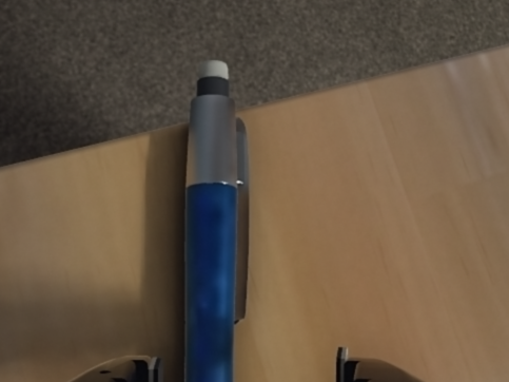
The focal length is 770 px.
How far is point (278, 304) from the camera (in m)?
0.16
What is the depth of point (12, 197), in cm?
15.1
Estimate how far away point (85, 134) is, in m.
0.92
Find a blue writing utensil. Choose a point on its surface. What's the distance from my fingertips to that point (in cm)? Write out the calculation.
Where the fingertips would meet: at (232, 368), depth ≈ 13.4 cm
Blue writing utensil: at (220, 258), depth ≈ 14.9 cm
Ahead = object depth − fingertip depth = 14.9 − 13.4 = 1.5 cm
Right of the fingertips ≈ -0.2 cm
Down from the fingertips ≈ -1.7 cm
Straight-line distance = √(ahead² + right² + down²) = √(1.5² + (-0.2)² + (-1.7)²) = 2.3 cm
